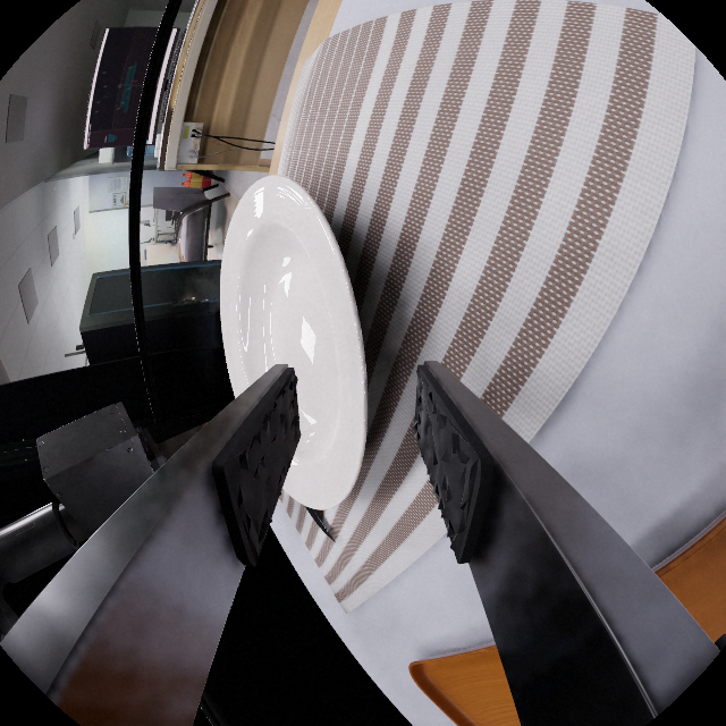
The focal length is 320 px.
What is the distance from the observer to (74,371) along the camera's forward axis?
87.1 centimetres

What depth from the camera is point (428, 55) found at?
92 mm

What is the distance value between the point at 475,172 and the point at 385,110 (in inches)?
2.61

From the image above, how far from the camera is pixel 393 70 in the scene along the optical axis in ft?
0.36

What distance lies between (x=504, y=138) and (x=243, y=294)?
0.22m

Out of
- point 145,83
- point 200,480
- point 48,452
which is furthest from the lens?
point 145,83

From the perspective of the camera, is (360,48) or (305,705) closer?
(360,48)

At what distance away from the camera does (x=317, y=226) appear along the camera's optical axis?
0.12 m

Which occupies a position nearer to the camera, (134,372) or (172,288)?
(134,372)

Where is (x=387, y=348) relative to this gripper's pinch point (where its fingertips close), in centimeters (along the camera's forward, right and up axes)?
(6.0, 1.3, 1.8)

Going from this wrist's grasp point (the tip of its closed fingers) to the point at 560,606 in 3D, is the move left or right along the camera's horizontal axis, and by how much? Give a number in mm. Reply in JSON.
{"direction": "right", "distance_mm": 20}

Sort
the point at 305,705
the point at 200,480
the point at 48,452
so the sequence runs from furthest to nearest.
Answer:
1. the point at 305,705
2. the point at 48,452
3. the point at 200,480

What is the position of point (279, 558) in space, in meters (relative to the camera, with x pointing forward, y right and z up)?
(1.107, -0.345, -0.809)

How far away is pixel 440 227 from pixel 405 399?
3.08 inches

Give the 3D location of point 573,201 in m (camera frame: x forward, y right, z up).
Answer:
(0.072, 0.063, 0.049)

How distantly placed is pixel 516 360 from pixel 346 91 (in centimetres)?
17.4

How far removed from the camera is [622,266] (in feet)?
0.21

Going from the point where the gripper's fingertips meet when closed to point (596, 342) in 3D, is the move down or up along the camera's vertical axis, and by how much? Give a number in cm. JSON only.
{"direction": "up", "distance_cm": 1.8}

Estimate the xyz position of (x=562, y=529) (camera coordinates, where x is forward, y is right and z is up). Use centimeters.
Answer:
(2.4, 1.9, -1.6)

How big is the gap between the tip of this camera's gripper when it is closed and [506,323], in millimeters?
58

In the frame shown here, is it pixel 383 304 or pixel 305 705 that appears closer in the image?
pixel 383 304

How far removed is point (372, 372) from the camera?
0.539 ft

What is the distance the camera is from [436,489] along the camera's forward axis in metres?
0.06

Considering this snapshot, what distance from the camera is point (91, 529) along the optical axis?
16.5 cm

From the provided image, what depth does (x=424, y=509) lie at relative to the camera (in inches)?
5.91

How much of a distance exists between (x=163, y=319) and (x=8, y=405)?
0.85 meters

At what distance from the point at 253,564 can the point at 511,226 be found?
11.6cm
